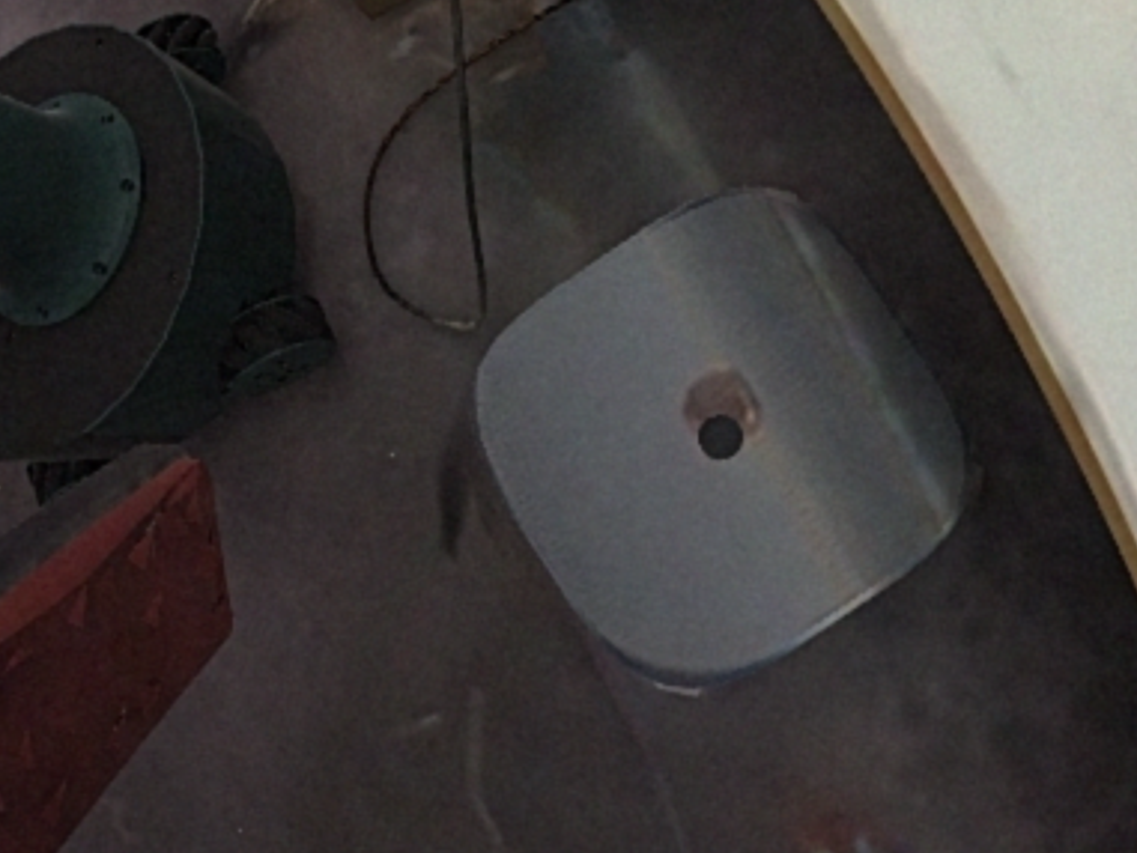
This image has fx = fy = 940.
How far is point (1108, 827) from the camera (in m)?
1.013
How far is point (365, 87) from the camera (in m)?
1.077
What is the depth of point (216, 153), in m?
0.838
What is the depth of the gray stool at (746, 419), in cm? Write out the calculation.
Actual size ~ 27.7 cm
Endpoints: (540, 557), (903, 316)
Size in pixels = sqrt((903 - 540)**2 + (557 - 316)**2) = 436 px
Depth = focal length * actual size / size in pixels = 940 * 27.7 / 436 = 59.7 cm
